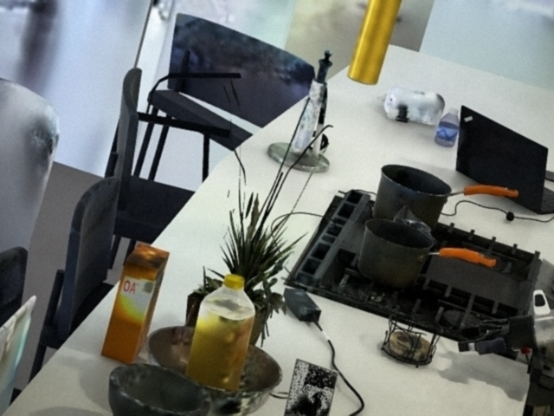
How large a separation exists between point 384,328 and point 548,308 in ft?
1.354

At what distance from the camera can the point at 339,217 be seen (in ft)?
16.977

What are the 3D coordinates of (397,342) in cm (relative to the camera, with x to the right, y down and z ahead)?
(26.6, 29.7, 444.5)

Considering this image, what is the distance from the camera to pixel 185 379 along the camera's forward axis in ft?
12.458

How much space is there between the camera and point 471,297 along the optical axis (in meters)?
4.889

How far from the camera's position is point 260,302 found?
13.716 feet

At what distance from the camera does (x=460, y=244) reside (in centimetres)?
537.6

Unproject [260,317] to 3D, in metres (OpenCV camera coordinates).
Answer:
(-0.035, 0.224, 4.137)

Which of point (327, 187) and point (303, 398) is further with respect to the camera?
point (327, 187)

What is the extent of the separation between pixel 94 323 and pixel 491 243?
4.769 feet

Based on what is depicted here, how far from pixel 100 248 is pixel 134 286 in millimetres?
1020

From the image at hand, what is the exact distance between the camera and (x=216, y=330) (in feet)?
12.881

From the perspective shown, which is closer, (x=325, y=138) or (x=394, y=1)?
(x=394, y=1)

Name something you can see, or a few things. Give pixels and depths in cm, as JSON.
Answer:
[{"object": "potted plant", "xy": [254, 254], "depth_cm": 403.9}, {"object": "gray pot", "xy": [401, 251], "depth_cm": 475.5}, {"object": "oil bottle", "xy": [214, 360], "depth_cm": 394.1}, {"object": "orange carton", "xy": [140, 265], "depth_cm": 400.8}, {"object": "open laptop", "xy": [519, 161], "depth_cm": 573.5}]

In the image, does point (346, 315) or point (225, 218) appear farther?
point (225, 218)

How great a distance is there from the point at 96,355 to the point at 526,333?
3.173 ft

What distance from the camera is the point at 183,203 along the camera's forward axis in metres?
5.817

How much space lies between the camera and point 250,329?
396.5cm
